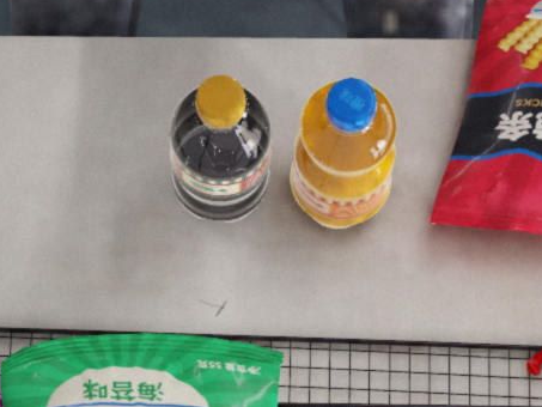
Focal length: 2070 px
the point at column 475, row 12 distance to camera: 2.22 metres
the point at column 108, row 358 vs the cola bottle at column 221, row 172 closest: the point at column 108, row 358
nearer to lens (the point at column 342, row 247 / the point at column 276, row 34): the point at column 342, row 247
viewer distance to the orange drink bottle at column 365, row 157: 1.21 metres
the point at column 428, row 354 camera depth: 1.30 metres
range to the point at column 339, row 65: 1.36 metres
the point at column 159, row 283 camera depth: 1.31 metres
